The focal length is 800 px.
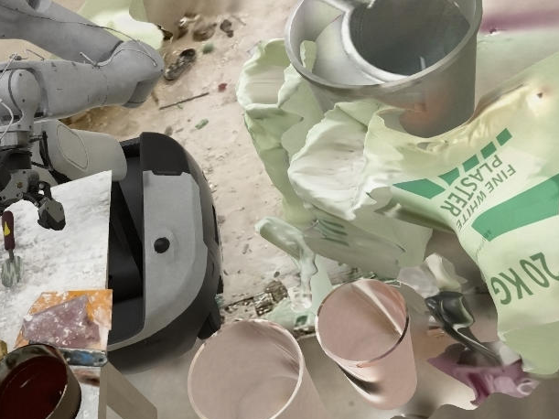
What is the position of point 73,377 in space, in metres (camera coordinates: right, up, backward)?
(-0.367, -0.300, -1.422)

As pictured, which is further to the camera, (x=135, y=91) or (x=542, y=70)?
(x=542, y=70)

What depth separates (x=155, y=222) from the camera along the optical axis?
2.268m

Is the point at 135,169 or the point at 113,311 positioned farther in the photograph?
the point at 135,169

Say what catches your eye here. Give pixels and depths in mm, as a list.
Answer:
- purple flat sheet (65, 332): 1535 mm
- scraper (8, 275): 1663 mm
- open green sack (329, 157): 2079 mm
- pink bucket (363, 329): 2143 mm

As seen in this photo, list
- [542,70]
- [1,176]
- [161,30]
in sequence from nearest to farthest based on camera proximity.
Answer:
[1,176]
[542,70]
[161,30]

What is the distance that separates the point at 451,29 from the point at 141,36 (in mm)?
1407

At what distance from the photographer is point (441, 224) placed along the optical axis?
2.019 metres

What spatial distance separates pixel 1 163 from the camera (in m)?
1.265

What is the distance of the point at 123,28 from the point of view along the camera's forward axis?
121.84 inches

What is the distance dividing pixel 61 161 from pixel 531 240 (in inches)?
43.51

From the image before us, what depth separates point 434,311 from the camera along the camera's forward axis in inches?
75.77

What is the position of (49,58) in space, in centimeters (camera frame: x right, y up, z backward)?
(-99.4, 65.5, -345.3)

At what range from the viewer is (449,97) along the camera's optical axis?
2.131 m

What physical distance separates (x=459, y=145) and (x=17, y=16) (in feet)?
3.816

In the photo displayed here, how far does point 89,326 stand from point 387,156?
87.7 cm

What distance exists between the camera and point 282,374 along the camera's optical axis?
185.4cm

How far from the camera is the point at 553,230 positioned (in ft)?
5.944
